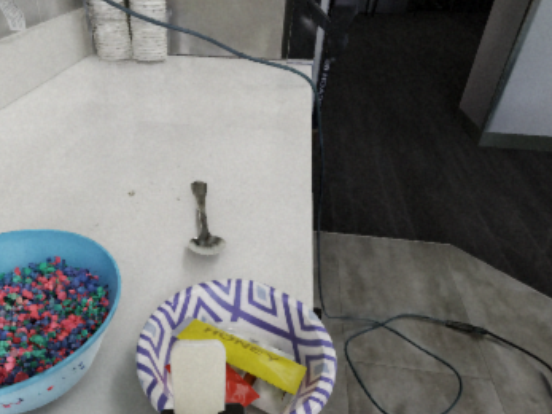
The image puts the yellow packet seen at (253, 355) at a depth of thirty-one centimetres.
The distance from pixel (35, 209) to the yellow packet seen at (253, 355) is thirty-six centimetres.
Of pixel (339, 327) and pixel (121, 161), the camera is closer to pixel (121, 161).
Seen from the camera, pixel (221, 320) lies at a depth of thirty-six centimetres.
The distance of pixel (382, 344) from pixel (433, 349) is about seventeen centimetres.
